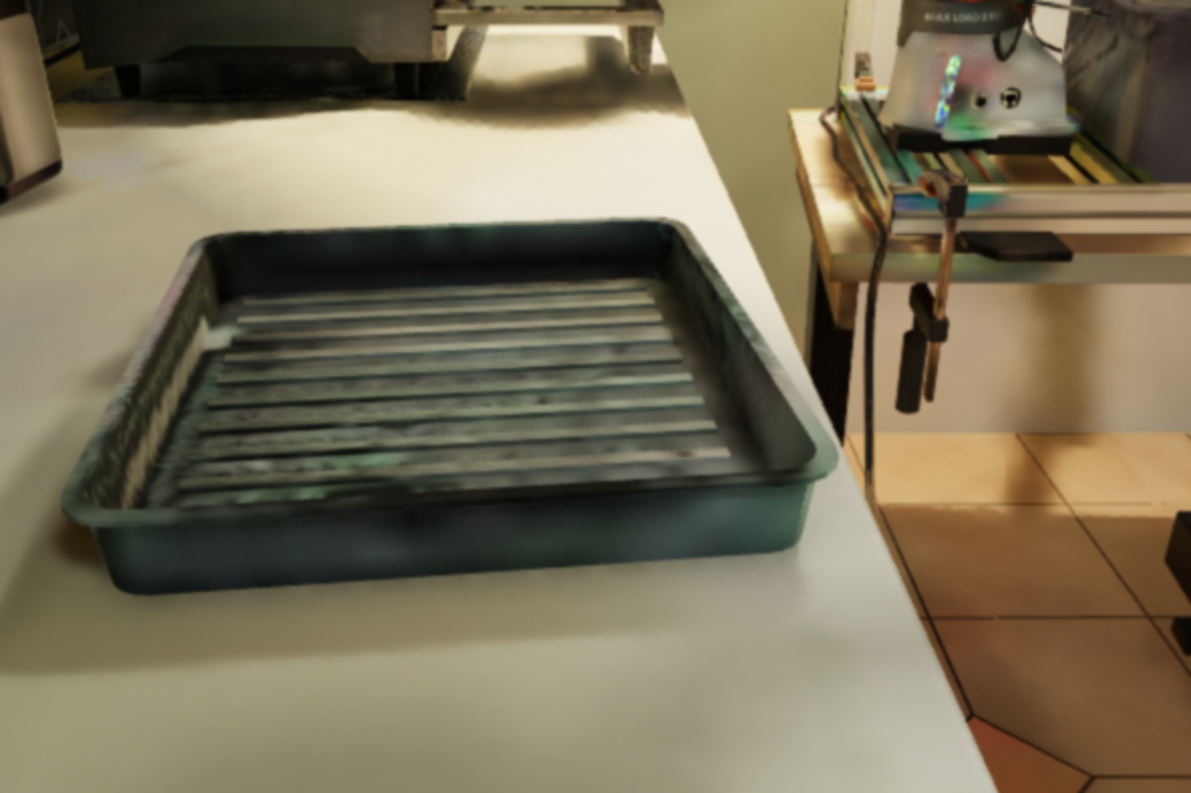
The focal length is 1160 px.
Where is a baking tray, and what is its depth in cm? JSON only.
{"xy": [566, 367], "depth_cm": 50.5}
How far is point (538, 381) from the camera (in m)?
0.49
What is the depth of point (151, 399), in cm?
43.9
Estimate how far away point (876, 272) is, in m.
1.10
